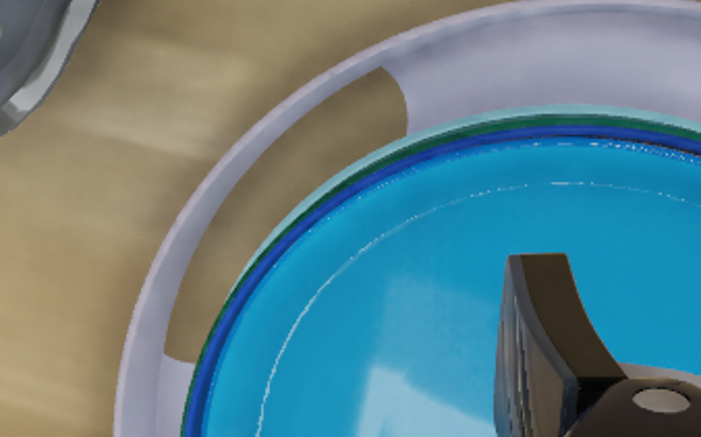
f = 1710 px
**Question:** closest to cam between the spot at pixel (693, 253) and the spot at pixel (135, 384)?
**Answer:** the spot at pixel (693, 253)

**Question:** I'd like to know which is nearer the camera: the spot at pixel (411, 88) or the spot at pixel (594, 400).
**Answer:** the spot at pixel (594, 400)

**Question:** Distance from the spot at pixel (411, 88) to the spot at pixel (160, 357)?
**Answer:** 9.8 cm

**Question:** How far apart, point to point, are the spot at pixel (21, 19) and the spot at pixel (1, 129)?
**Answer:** 2.7 cm

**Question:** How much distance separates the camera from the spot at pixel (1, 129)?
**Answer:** 39.2 cm

